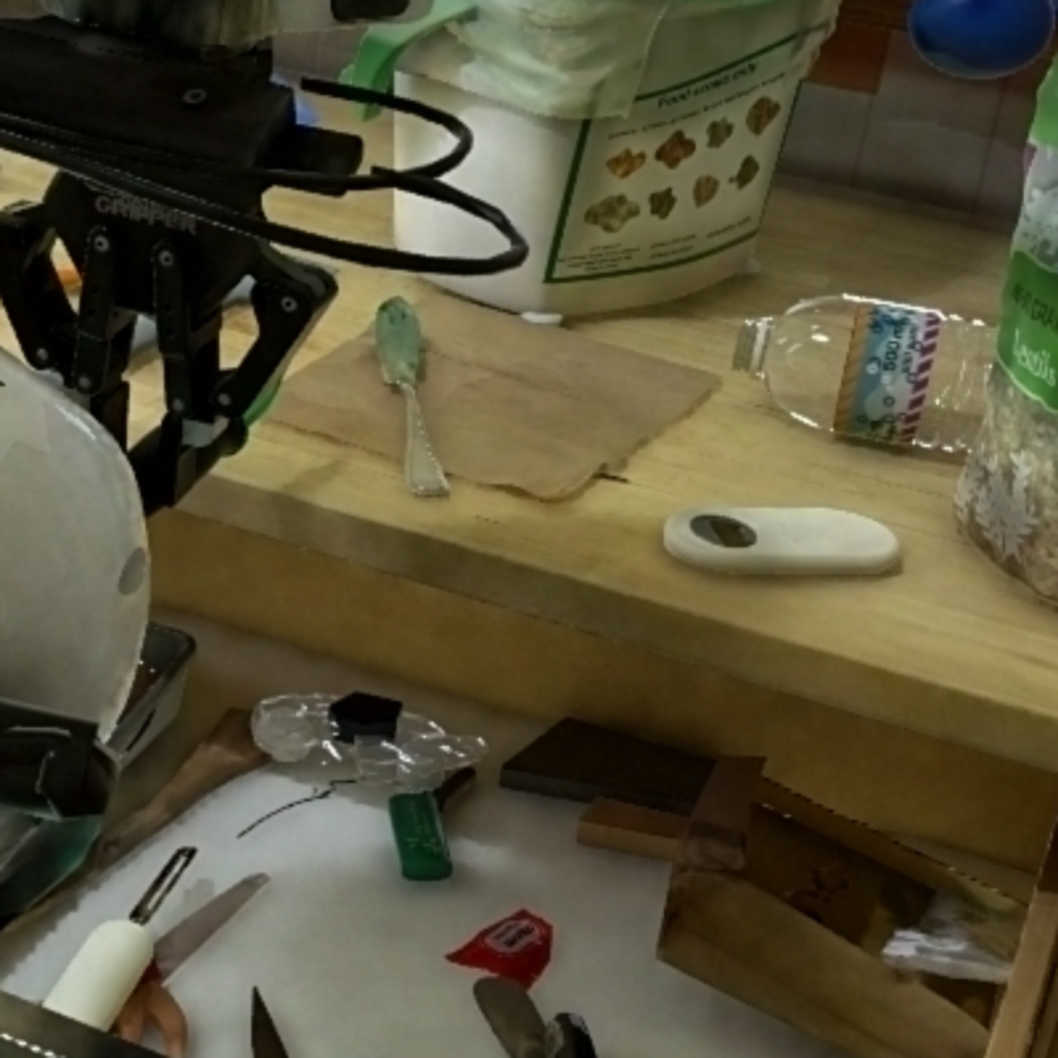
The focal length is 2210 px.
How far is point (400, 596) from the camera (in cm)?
119.8
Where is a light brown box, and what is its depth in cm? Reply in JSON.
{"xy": [810, 987], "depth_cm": 92.2}
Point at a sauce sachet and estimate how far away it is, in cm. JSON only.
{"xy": [501, 945], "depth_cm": 99.9}
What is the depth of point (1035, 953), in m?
0.87
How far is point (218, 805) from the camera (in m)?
1.09
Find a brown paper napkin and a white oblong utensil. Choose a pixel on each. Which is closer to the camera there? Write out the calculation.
Brown paper napkin: pixel (482, 392), depth ~ 107.7 cm
White oblong utensil: pixel (863, 551), depth ~ 93.9 cm
Depths: 93.9 < 107.7
Answer: white oblong utensil
